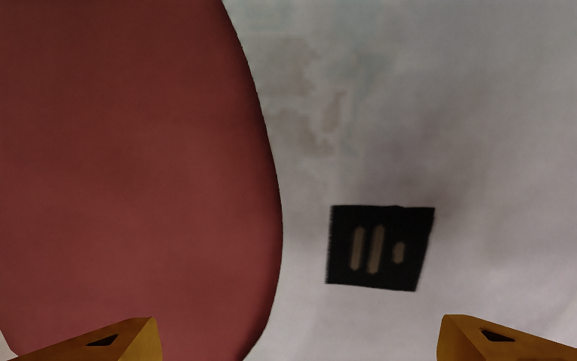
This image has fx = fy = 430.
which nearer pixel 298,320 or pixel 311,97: pixel 311,97
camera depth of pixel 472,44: 0.08 m
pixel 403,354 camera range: 0.14 m
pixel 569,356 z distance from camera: 0.07 m
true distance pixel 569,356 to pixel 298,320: 0.08 m
